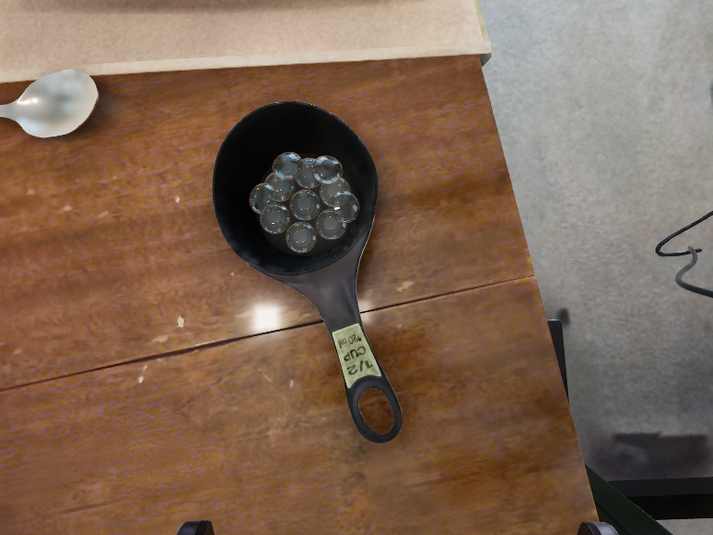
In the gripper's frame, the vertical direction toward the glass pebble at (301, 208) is up.
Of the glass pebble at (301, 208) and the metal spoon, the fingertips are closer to the glass pebble.
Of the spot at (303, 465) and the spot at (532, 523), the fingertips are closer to the spot at (303, 465).
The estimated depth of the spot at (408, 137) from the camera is 0.235 meters.
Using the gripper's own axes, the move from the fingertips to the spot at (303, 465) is 0.039 meters to the left, 0.085 meters down and 0.089 meters forward.
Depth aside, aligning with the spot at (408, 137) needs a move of 0.021 meters to the right and 0.084 meters up.
